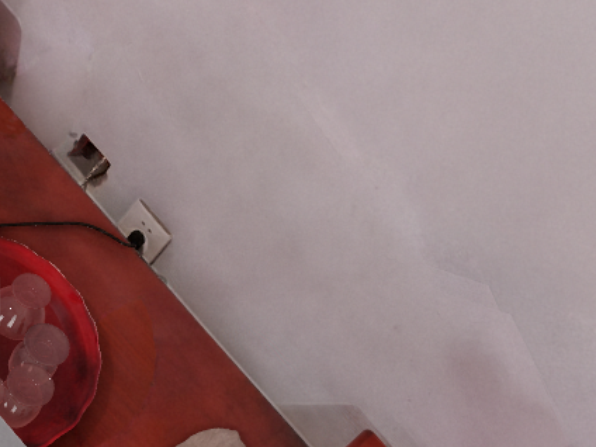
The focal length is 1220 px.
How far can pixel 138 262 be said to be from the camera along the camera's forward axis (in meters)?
1.95

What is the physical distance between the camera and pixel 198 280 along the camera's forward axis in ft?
6.60

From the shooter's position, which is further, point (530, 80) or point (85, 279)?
point (85, 279)

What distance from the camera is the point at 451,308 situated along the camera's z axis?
173.6 centimetres

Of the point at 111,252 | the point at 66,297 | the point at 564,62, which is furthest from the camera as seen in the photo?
the point at 111,252

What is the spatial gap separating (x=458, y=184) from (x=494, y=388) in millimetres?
315

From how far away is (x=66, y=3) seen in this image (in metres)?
1.93

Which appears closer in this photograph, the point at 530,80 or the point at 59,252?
the point at 530,80

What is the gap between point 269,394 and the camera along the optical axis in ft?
6.65

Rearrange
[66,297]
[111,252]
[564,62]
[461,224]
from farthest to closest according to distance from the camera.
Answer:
[111,252] > [66,297] > [461,224] > [564,62]

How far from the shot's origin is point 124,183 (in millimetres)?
2021

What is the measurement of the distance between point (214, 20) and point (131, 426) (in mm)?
607

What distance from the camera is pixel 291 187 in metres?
1.82

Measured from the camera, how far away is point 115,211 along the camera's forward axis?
2.06 m

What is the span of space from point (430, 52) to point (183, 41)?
0.42 meters

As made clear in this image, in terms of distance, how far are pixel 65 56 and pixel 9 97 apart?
7.00 inches

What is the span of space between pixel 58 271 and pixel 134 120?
287 millimetres

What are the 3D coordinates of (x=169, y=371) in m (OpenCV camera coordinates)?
(-0.198, 0.229, 1.869)

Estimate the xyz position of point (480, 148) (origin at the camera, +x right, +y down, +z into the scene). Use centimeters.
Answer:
(23.9, -9.9, 160.4)

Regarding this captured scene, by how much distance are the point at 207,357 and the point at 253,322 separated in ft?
0.35

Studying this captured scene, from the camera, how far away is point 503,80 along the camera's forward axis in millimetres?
1545

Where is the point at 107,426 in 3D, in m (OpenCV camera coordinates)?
(-0.278, 0.296, 1.763)

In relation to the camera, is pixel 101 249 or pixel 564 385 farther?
pixel 101 249
